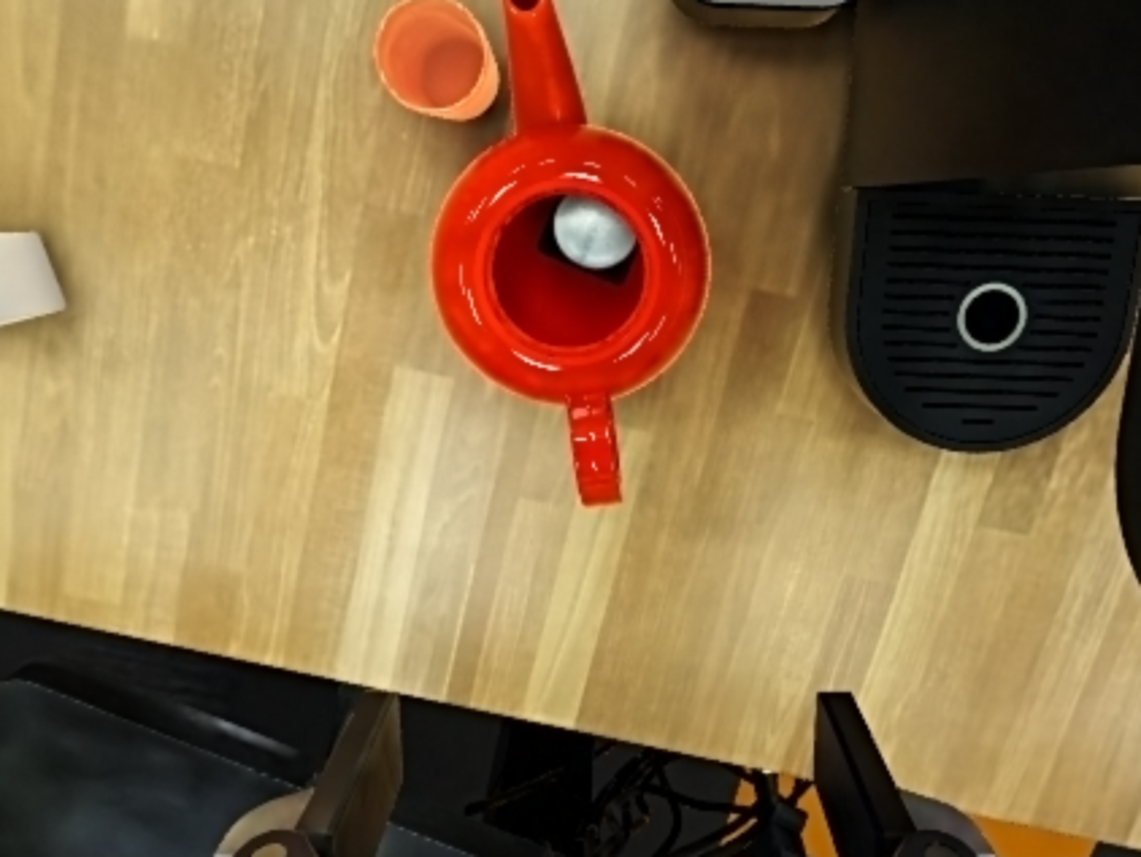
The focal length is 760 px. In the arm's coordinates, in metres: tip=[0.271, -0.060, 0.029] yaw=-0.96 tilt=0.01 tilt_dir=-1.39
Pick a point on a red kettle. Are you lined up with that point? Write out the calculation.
Red kettle: pixel (528, 323)
Going straight down, the gripper lands at: (607, 505)
Gap right in the image ~ -0.035 m
Gap up in the image ~ 0.058 m
Image right, in the arm's axes = (cos(yaw), sin(yaw)) = (cos(-0.96), sin(-0.96)) = (0.574, -0.819)
Image up, in the arm's axes = (-sin(yaw), cos(yaw)) = (0.819, 0.574)
Move = gap right * image right + gap up * image up = -0.035 * (0.574, -0.819) + 0.058 * (0.819, 0.574) = (0.027, 0.062) m
Goal = tip + move = (0.271, -0.060) + (0.027, 0.062) = (0.298, 0.002) m
Distance to move = sqrt(0.027**2 + 0.062**2) = 0.068 m
Lined up (within 0.02 m)? 0.068 >= 0.02, so no
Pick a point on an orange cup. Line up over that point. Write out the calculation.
Orange cup: pixel (409, 44)
Going straight down, the gripper lands at: (607, 505)
Gap right in the image ~ -0.077 m
Gap up in the image ~ 0.170 m
Image right, in the arm's axes = (cos(yaw), sin(yaw)) = (cos(-0.96), sin(-0.96)) = (0.574, -0.819)
Image up, in the arm's axes = (-sin(yaw), cos(yaw)) = (0.819, 0.574)
Move = gap right * image right + gap up * image up = -0.077 * (0.574, -0.819) + 0.170 * (0.819, 0.574) = (0.095, 0.161) m
Goal = tip + move = (0.271, -0.060) + (0.095, 0.161) = (0.366, 0.101) m
Distance to move = sqrt(0.095**2 + 0.161**2) = 0.187 m
Already lined up (within 0.02 m)? 0.187 >= 0.02, so no
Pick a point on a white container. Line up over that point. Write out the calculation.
White container: pixel (12, 260)
Going straight down, the gripper lands at: (607, 505)
Gap right in the image ~ -0.245 m
Gap up in the image ~ 0.086 m
Image right, in the arm's axes = (cos(yaw), sin(yaw)) = (cos(-0.96), sin(-0.96)) = (0.574, -0.819)
Image up, in the arm's axes = (-sin(yaw), cos(yaw)) = (0.819, 0.574)
Move = gap right * image right + gap up * image up = -0.245 * (0.574, -0.819) + 0.086 * (0.819, 0.574) = (-0.070, 0.250) m
Goal = tip + move = (0.271, -0.060) + (-0.070, 0.250) = (0.201, 0.190) m
Distance to move = sqrt((-0.070)**2 + 0.250**2) = 0.260 m
Already lined up (within 0.02 m)? 0.260 >= 0.02, so no
